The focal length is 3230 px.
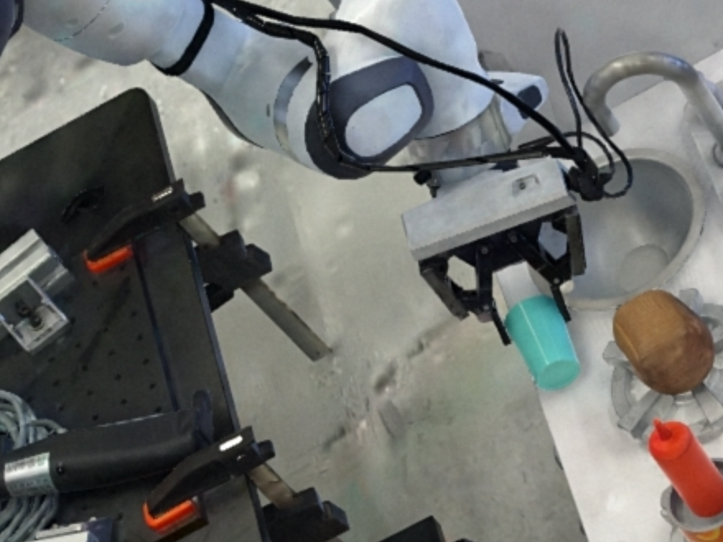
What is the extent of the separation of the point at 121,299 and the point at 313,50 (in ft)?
0.798

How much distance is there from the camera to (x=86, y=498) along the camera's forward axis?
2402 millimetres

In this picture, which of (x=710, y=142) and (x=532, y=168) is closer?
(x=532, y=168)

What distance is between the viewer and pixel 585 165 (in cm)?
250.9

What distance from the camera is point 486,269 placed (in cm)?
264.8

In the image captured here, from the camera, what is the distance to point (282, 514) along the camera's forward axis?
237.6 cm

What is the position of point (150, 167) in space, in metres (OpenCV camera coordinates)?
(-0.169, -0.083, 2.585)

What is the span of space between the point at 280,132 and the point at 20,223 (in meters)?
0.246

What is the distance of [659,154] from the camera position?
9.053ft

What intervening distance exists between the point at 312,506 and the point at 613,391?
0.360 metres

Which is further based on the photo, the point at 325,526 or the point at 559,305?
the point at 559,305

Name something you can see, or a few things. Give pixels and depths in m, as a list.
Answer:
- tap spout [664,63]: 2.612 m
- brown bread loaf [669,330]: 2.534 m
- teal cup [534,317]: 2.668 m

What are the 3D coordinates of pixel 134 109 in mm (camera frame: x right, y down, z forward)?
(-185, -131, 2632)

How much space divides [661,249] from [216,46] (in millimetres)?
471

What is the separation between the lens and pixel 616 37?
2.759 meters

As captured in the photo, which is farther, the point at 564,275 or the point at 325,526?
the point at 564,275

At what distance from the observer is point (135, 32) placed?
2361mm

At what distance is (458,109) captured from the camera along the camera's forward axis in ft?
8.355
